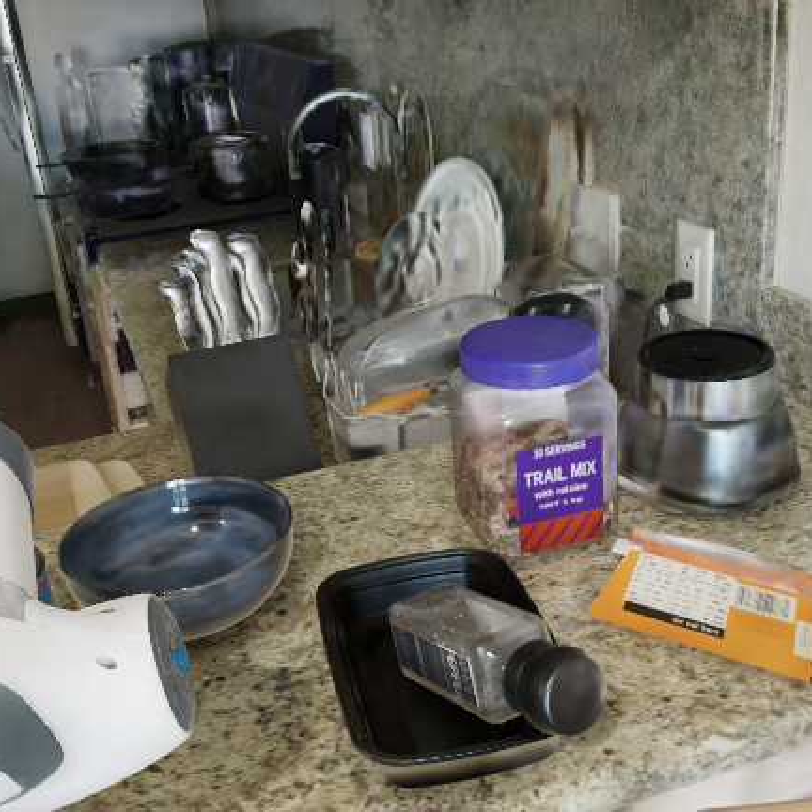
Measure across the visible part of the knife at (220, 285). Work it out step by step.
Actual size ≈ 12.7 cm
Edge pixels: (204, 231), (238, 341)
Size in pixels = sqrt((238 - 204)^2 + (341 - 231)^2) = 115 px
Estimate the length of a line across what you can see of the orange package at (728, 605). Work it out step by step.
Actual size ≈ 7.8 cm
Edge pixels: (714, 653), (745, 551)
Size in pixels = sqrt((745 - 714)^2 + (653 - 551)^2) = 107 px
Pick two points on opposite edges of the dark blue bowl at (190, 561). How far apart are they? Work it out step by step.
Actual size ≈ 17.3 cm
Edge pixels: (67, 587), (292, 531)
Size in pixels = sqrt((292 - 67)^2 + (587 - 531)^2) = 232 px
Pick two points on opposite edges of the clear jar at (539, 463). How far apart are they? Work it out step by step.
Actual size ≈ 14.3 cm
Edge pixels: (452, 463), (617, 463)
Size in pixels = 617 - 452 = 165 px
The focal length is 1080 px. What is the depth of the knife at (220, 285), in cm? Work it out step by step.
Depth = focal length * actual size / size in pixels = 1080 * 12.7 / 115 = 119.3 cm
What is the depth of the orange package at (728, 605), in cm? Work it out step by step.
Depth = focal length * actual size / size in pixels = 1080 * 7.8 / 107 = 78.7 cm
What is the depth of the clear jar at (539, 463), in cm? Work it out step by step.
Depth = focal length * actual size / size in pixels = 1080 * 14.3 / 165 = 93.6 cm
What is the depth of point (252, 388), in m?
1.144
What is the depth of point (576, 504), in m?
0.889
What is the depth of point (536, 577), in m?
0.878
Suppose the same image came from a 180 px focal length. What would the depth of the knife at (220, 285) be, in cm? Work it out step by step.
Depth = focal length * actual size / size in pixels = 180 * 12.7 / 115 = 19.9 cm
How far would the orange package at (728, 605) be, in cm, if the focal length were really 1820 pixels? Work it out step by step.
Depth = focal length * actual size / size in pixels = 1820 * 7.8 / 107 = 132.7 cm
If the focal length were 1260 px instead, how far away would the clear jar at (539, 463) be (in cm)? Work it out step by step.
Depth = focal length * actual size / size in pixels = 1260 * 14.3 / 165 = 109.2 cm
